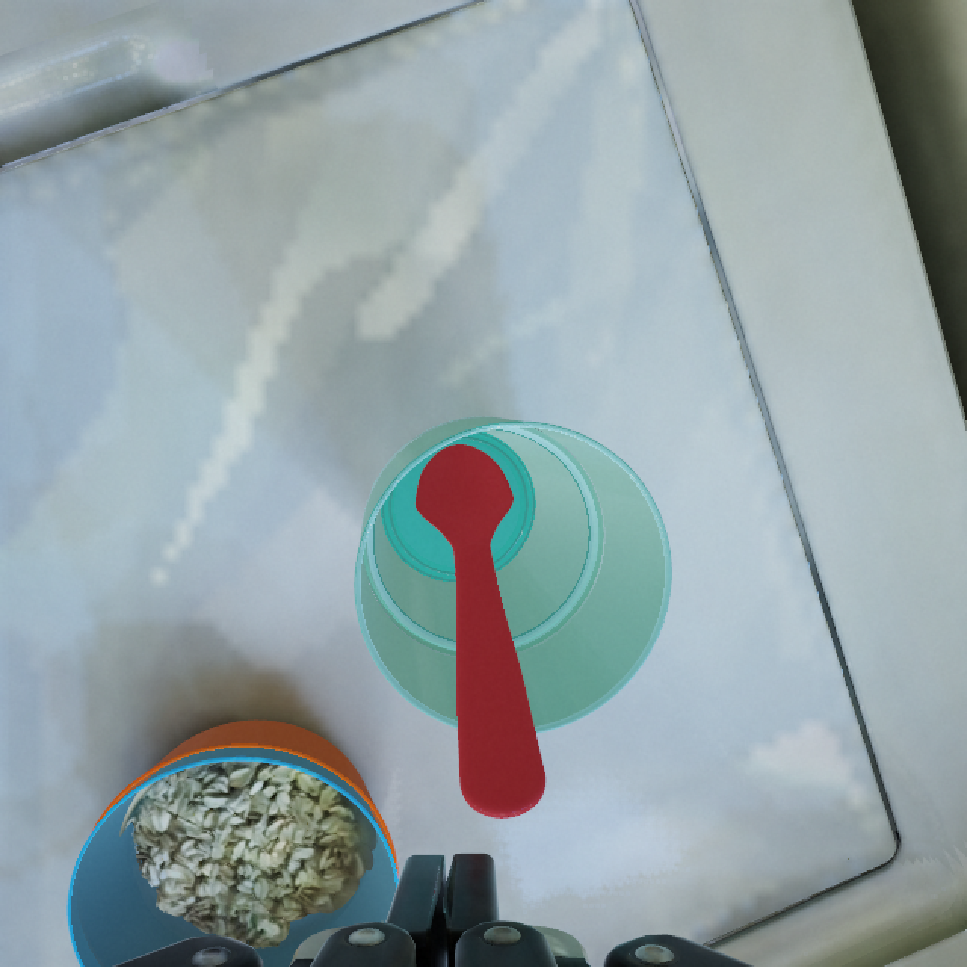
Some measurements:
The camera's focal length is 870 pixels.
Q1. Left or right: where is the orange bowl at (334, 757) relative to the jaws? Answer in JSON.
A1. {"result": "left"}

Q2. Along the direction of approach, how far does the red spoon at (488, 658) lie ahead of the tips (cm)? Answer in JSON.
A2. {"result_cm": 8.6}

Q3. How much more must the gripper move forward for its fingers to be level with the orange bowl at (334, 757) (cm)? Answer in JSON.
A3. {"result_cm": 19.5}

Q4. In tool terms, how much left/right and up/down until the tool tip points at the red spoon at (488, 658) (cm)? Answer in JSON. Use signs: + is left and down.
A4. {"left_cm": -0.7, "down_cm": -3.7}

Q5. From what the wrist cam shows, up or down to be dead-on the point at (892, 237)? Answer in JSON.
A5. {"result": "up"}

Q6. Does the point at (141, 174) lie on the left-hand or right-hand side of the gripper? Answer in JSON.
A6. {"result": "left"}

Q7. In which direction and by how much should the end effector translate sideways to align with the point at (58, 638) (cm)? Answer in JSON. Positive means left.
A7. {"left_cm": 16.7}

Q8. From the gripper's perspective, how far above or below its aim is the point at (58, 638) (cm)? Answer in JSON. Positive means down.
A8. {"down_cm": -3.5}

